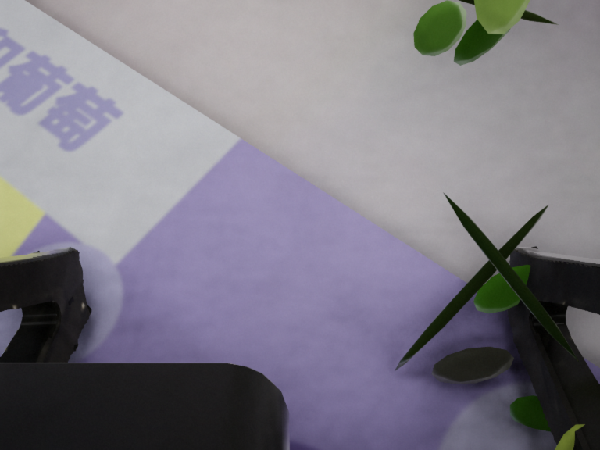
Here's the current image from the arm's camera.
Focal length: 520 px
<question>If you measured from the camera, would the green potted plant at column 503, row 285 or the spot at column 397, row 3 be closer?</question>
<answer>the green potted plant at column 503, row 285</answer>
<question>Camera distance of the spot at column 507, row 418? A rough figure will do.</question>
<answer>about 10 centimeters</answer>
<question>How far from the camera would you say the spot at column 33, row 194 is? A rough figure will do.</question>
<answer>about 13 centimeters</answer>
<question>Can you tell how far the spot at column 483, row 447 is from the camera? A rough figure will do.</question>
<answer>about 10 centimeters</answer>
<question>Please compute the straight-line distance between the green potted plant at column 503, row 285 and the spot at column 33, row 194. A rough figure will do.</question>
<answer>about 11 centimeters</answer>
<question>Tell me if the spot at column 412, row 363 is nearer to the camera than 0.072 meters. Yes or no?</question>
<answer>no</answer>
